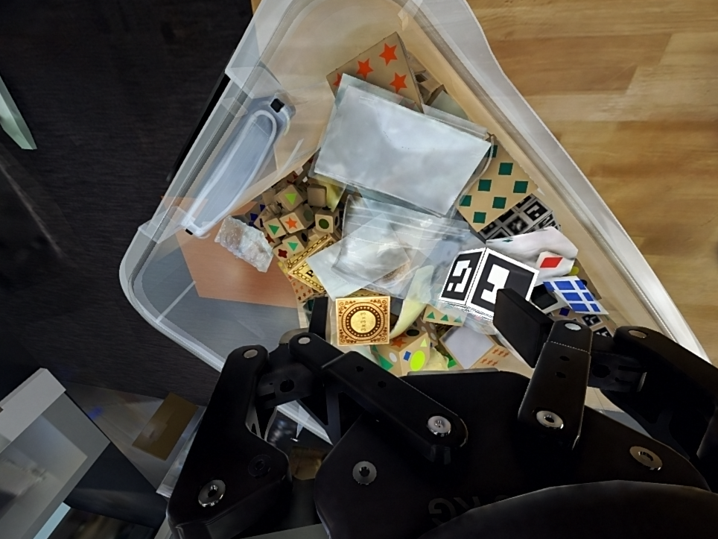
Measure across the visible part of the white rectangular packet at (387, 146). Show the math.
True size ≈ 12.3 cm
Endpoints: (324, 124), (478, 178)
Size in pixels = sqrt((478 - 324)^2 + (178 - 124)^2) = 163 px
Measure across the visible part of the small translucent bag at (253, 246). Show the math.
True size ≈ 5.7 cm
Endpoints: (221, 225), (271, 258)
Size in pixels = sqrt((271 - 221)^2 + (258 - 225)^2) = 60 px
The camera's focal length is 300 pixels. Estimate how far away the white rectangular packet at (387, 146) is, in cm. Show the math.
Depth = focal length * true size / size in pixels = 300 * 12.3 / 163 = 22.6 cm
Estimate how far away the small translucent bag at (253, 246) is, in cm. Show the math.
Depth = focal length * true size / size in pixels = 300 * 5.7 / 60 = 28.5 cm
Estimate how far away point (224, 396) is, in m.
0.086
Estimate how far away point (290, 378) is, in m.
0.108
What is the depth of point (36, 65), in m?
1.159
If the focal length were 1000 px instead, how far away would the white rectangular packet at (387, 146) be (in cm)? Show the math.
Depth = focal length * true size / size in pixels = 1000 * 12.3 / 163 = 75.5 cm
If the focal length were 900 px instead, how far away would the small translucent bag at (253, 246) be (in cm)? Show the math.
Depth = focal length * true size / size in pixels = 900 * 5.7 / 60 = 85.5 cm
